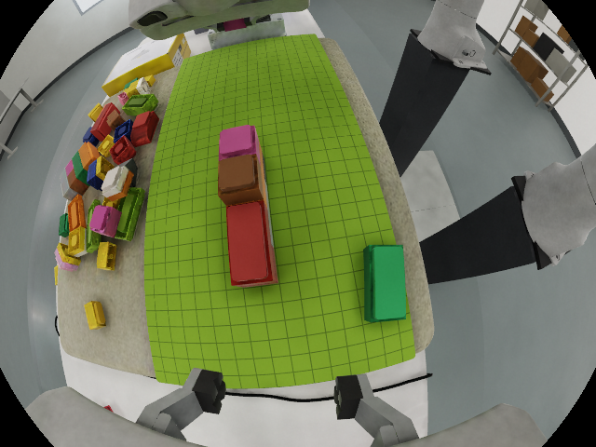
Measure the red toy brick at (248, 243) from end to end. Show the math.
Actual size ~ 6.3 cm
Opposite edges: (244, 203), (253, 284)
Size in pixels = sqrt((253 - 244)**2 + (284 - 203)**2) = 81 px
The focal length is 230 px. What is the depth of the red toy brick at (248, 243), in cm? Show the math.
Distance = focal length * actual size / size in pixels = 230 * 6.3 / 81 = 17.9 cm
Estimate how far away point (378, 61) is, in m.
1.410
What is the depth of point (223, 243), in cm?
20.4
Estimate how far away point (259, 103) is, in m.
0.259
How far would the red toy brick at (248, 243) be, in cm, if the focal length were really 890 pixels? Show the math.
Distance = focal length * actual size / size in pixels = 890 * 6.3 / 81 = 69.2 cm
